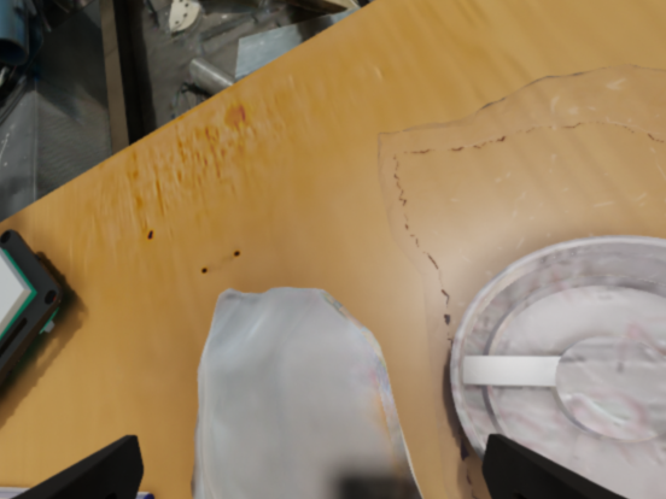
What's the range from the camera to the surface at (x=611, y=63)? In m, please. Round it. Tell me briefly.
Roughly 0.16 meters.

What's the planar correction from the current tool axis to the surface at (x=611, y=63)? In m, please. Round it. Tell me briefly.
0.13 meters to the right and 0.12 meters up, roughly.

